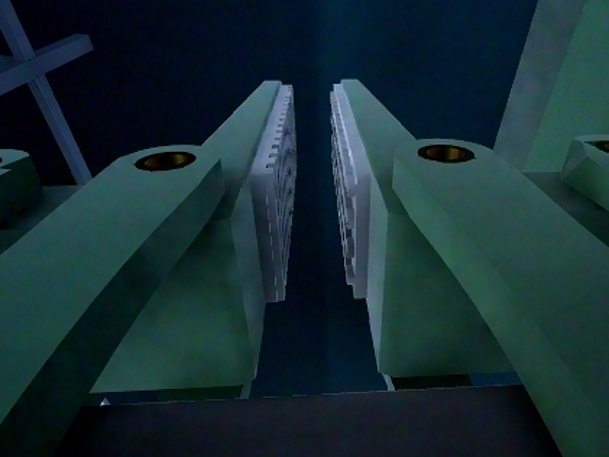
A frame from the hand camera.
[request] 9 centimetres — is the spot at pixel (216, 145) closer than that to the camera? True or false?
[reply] True
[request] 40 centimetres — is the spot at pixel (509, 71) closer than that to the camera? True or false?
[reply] False
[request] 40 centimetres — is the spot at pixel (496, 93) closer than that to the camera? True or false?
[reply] False
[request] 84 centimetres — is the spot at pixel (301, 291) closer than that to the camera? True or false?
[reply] False
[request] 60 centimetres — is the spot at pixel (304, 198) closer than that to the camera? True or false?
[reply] False
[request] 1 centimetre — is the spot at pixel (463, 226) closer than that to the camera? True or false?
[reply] False
